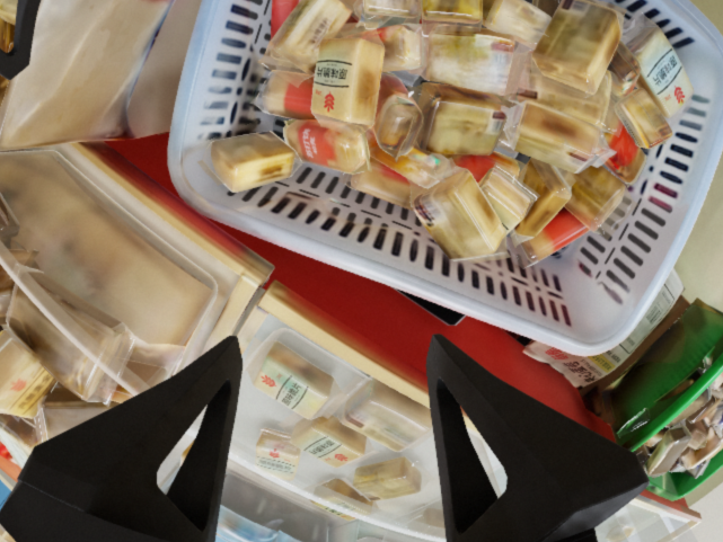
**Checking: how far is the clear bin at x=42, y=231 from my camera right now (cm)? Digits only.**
17.1

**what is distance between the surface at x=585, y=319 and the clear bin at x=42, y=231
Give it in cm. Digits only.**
46.3

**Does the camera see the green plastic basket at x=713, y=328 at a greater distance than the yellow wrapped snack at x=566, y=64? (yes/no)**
Yes.

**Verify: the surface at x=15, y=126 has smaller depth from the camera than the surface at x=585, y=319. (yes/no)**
Yes.

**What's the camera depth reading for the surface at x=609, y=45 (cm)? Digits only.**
17.0

